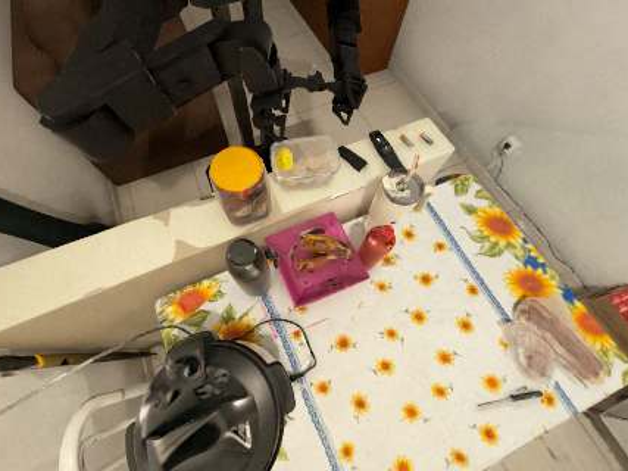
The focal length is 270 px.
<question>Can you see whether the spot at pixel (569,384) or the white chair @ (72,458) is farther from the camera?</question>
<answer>the spot at pixel (569,384)</answer>
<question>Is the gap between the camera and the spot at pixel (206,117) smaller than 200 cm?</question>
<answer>yes</answer>
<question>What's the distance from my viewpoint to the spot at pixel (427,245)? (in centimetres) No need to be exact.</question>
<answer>95 cm</answer>
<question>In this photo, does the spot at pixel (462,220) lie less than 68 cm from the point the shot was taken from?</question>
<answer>no</answer>
